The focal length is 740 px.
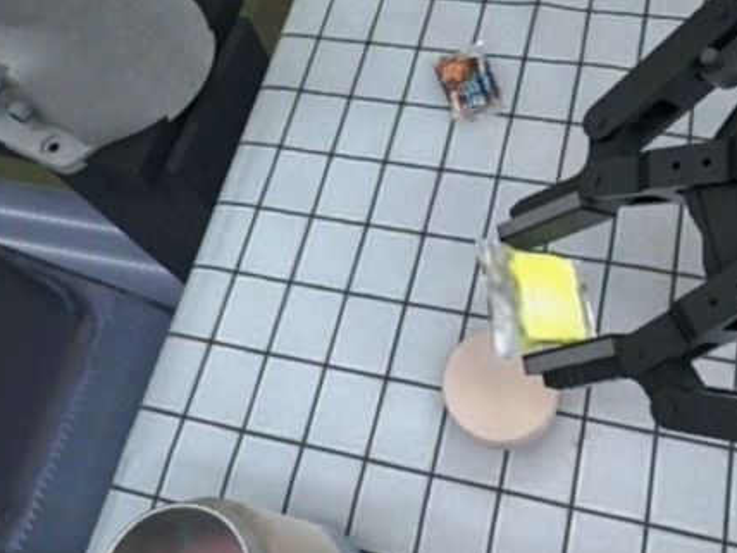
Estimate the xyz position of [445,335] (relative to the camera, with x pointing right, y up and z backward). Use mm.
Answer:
(46, -35, -442)

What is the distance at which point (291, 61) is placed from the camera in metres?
0.545

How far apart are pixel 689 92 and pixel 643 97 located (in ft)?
0.056

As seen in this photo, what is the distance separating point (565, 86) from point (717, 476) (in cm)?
26.1

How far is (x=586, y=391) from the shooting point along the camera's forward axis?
0.413 m

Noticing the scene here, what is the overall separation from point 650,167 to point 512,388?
0.204 m

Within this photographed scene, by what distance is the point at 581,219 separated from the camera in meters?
0.250

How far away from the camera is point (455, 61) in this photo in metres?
0.508

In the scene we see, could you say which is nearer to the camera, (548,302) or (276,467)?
(548,302)

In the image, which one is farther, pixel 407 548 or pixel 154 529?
pixel 407 548

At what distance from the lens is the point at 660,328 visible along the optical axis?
0.707ft

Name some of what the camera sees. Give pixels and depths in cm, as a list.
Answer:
- yellow wrapped candy (515, 310): 25.7 cm
- dark brown wrapped candy (476, 81): 49.6 cm

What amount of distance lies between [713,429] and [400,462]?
239 millimetres

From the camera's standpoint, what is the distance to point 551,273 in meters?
0.271

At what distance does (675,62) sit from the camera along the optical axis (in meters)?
0.216

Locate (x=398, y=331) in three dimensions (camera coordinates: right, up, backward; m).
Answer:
(0.019, -0.033, -0.449)

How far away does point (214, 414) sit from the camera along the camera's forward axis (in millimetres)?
454

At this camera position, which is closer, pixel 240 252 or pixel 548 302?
pixel 548 302
